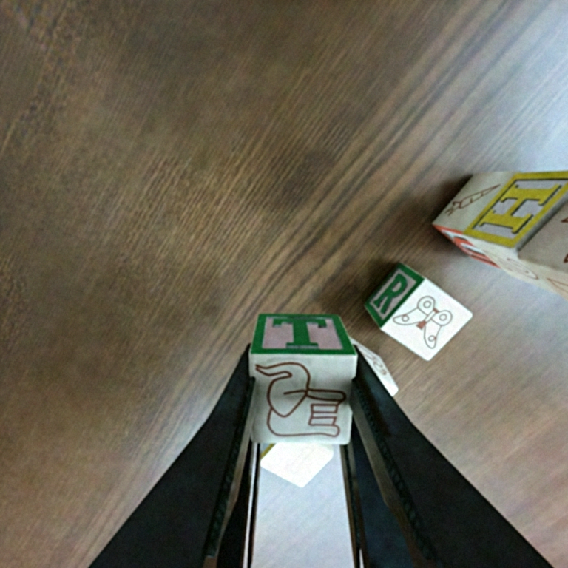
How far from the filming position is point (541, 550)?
0.758ft

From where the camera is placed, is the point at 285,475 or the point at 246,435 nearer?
the point at 246,435

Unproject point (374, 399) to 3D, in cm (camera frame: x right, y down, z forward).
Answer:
(2.3, 2.9, 7.5)

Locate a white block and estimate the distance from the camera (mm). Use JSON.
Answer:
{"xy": [309, 404], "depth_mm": 85}

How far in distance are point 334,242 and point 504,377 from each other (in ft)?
0.44

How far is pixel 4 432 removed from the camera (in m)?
0.19

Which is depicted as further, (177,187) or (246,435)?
(177,187)

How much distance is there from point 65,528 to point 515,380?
1.059 feet

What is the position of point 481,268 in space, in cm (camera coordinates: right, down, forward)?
(10.5, -0.8, 15.9)

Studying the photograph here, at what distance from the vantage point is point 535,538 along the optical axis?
226mm

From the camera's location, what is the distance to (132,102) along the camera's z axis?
133 millimetres

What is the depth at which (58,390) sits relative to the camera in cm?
18.0

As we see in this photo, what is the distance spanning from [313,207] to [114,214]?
0.10 m

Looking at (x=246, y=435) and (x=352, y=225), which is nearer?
(x=246, y=435)

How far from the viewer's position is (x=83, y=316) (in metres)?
0.17

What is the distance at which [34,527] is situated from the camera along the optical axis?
217 millimetres

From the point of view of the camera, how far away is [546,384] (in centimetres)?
18.3

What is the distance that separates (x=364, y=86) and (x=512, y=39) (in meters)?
0.06
